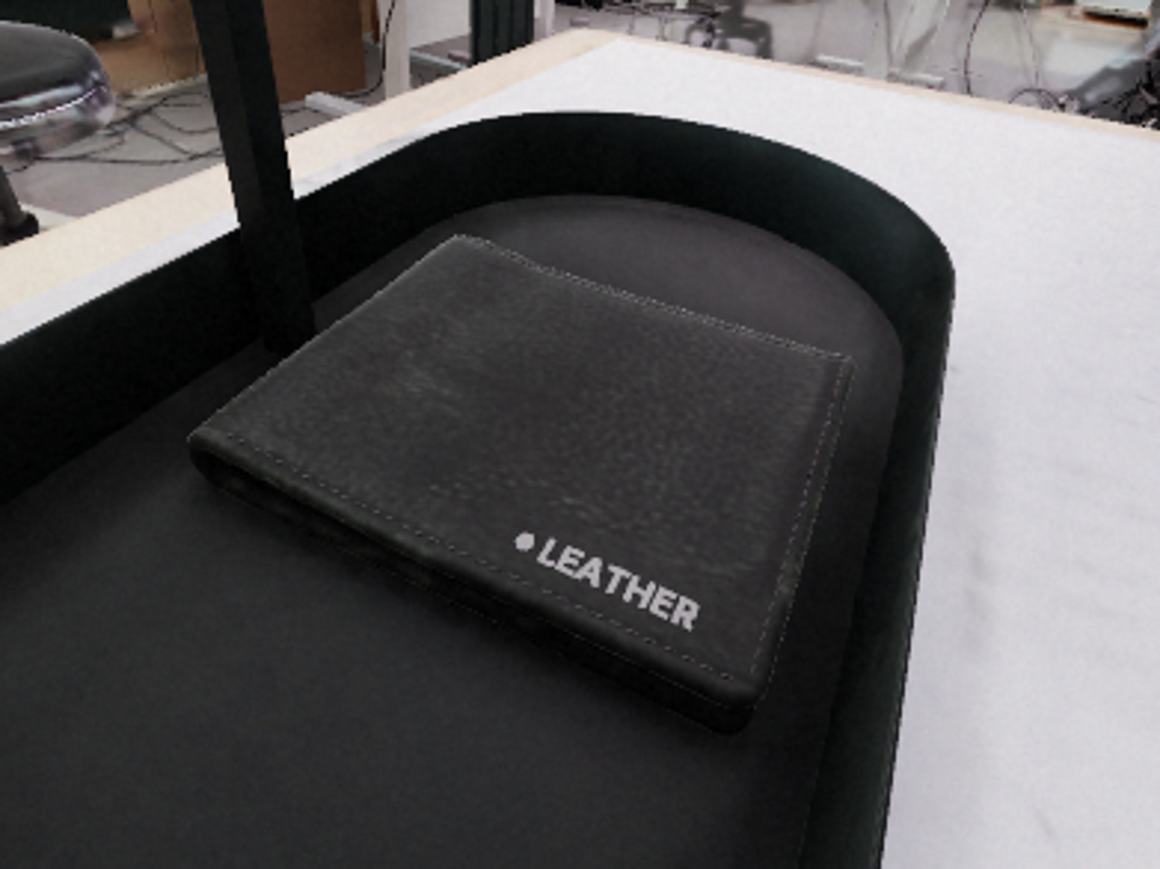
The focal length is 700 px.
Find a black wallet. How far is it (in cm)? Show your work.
Position in the image: (416, 422)
Opposite edges: (330, 326), (803, 556)
Size in pixels = √((803 - 330)² + (556 - 326)²) = 526 px
Physical size ≈ 10.8 cm
Depth = focal length × physical size / size in pixels = 700 × 10.8 / 526 = 14.4 cm
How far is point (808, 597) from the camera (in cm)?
13.1
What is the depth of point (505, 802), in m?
0.101
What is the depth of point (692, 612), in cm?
11.2
